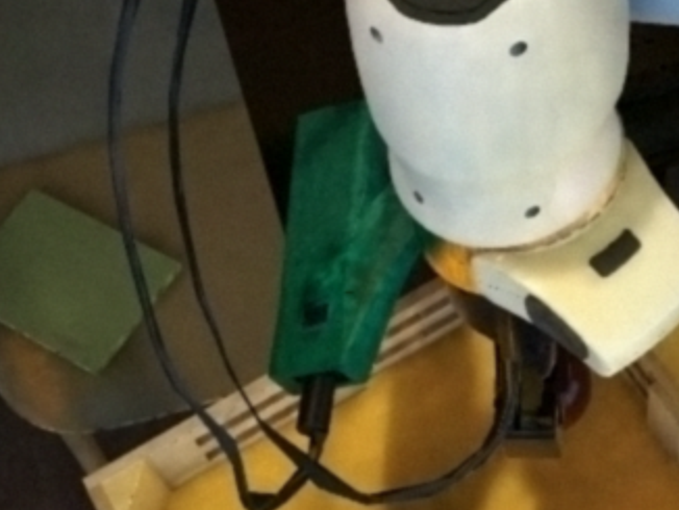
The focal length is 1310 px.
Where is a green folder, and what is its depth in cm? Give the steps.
Position in the image: (55, 267)
Edge pixels: (27, 336), (93, 218)
Size in pixels = sqrt((93 - 27)^2 + (336 - 218)^2) = 135 px
True size: about 17.2 cm
Depth = focal length * true size / size in pixels = 1310 * 17.2 / 135 = 166.9 cm
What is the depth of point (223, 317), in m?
1.552
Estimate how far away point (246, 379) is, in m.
1.511
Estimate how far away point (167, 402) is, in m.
1.511
